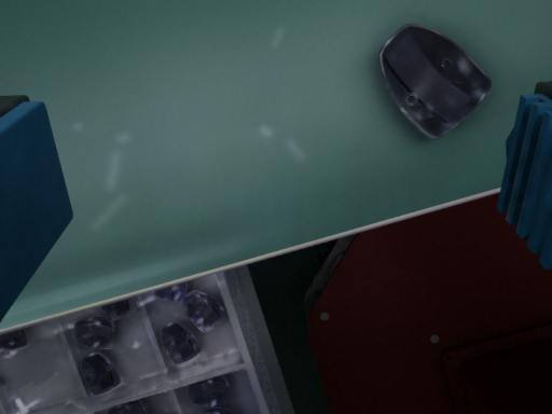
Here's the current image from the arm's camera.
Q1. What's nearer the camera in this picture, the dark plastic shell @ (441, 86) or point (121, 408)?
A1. The dark plastic shell @ (441, 86)

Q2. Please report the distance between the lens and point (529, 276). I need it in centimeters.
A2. 68.9 centimeters

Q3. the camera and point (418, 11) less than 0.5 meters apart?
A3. Yes

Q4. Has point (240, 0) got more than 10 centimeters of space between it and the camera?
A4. Yes

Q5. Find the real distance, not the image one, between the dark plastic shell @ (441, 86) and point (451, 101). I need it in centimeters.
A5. 0.8 centimeters

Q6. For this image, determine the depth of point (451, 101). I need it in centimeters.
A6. 21.0 centimeters

